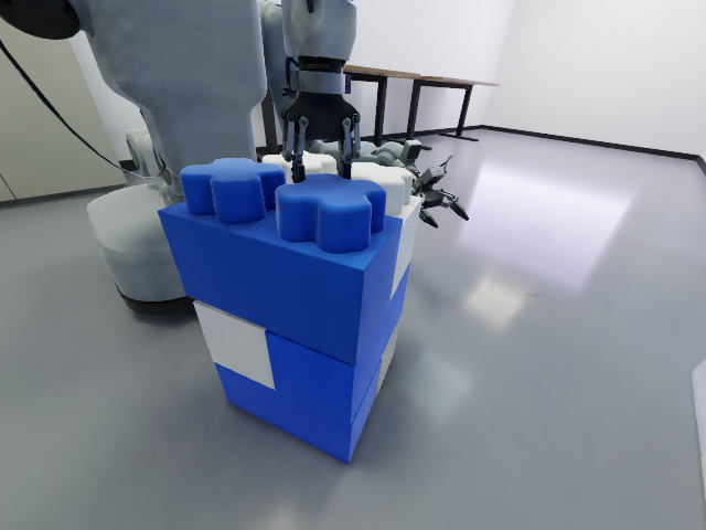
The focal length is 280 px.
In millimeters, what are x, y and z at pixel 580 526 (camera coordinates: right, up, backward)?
(401, -456, -466)

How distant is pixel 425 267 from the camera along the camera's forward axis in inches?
44.60

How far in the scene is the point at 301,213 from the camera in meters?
0.313

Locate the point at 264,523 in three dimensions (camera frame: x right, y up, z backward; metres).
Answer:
(-0.145, -0.432, -0.465)

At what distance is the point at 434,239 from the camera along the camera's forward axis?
1352 mm

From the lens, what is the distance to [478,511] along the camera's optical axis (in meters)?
0.481

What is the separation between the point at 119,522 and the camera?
0.465 meters

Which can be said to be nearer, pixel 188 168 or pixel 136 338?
pixel 188 168

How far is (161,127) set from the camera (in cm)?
59.0

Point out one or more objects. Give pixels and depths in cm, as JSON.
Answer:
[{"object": "stacking block", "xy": [312, 276], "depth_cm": 32.2}]

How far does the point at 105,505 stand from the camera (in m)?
0.484

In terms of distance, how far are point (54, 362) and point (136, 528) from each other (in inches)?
19.56

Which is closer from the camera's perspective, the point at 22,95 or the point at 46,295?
the point at 46,295

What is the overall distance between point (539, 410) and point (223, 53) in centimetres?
105.7

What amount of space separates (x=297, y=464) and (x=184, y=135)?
0.715m

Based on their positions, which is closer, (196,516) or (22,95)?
(196,516)

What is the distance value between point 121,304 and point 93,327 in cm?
9.9

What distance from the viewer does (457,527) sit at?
464mm
